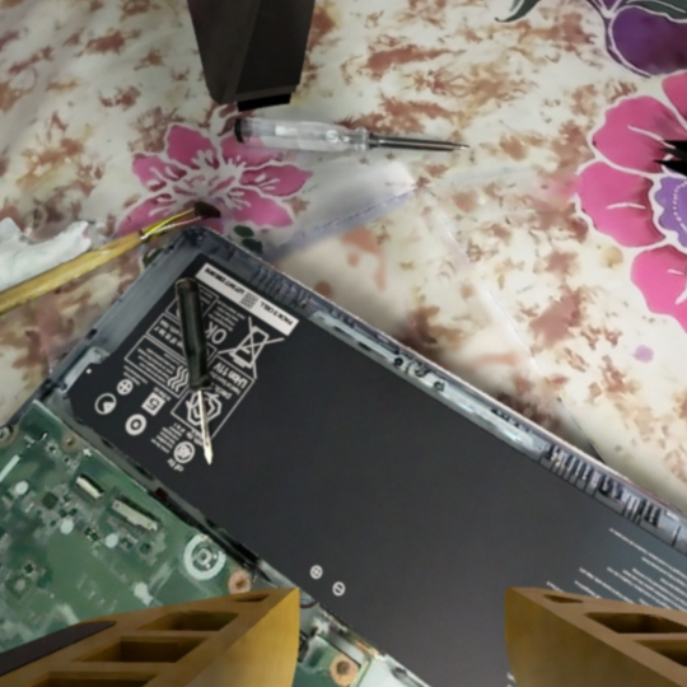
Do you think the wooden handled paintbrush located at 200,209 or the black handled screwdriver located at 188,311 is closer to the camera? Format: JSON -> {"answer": "black handled screwdriver"}
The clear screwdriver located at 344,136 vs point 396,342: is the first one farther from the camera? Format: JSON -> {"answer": true}
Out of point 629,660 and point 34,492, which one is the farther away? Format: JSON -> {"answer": "point 34,492"}
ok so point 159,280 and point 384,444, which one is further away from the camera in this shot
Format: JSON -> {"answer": "point 159,280"}
